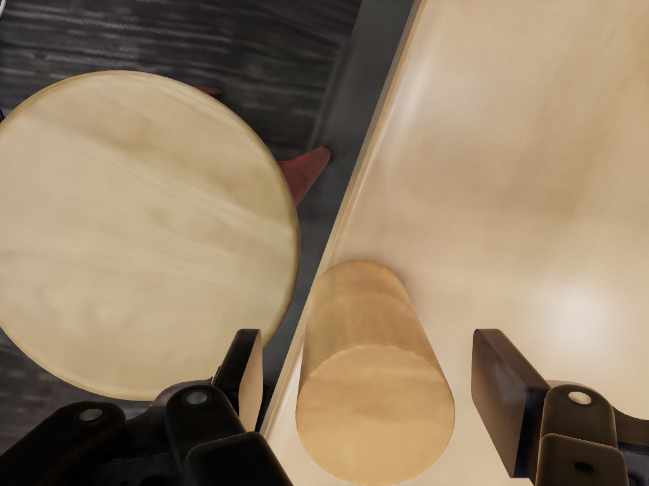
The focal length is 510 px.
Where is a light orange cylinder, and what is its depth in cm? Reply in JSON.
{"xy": [358, 324], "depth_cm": 12.8}
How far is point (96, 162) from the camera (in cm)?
48.7
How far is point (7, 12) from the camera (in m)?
1.093
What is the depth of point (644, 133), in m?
0.181
